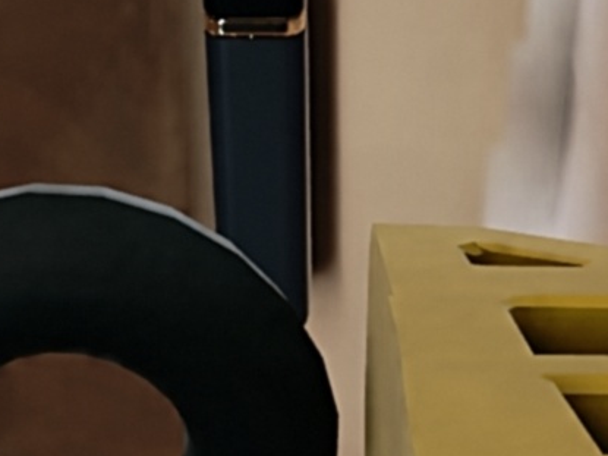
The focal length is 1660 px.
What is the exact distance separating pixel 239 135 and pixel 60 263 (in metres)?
0.17

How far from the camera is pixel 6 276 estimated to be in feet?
0.25

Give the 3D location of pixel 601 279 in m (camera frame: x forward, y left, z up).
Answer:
(0.065, -0.012, -0.002)

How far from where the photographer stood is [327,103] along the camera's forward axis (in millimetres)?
264

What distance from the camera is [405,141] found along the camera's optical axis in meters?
0.27

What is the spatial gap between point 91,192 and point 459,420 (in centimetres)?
3.8

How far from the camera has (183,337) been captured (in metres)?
0.08

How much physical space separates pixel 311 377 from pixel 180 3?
181 millimetres

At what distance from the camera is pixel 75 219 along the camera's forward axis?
0.08 m

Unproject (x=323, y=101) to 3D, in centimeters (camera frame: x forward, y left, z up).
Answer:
(26.4, -0.3, 2.0)

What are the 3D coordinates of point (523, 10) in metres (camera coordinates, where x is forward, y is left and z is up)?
(0.255, -0.033, 0.033)

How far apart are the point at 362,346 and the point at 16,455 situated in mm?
69

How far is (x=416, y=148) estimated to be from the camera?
26.8 centimetres

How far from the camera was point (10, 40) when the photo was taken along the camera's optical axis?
0.26 metres

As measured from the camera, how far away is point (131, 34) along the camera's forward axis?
0.26 m

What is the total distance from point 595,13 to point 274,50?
46 mm

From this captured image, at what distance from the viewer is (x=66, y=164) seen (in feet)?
0.89
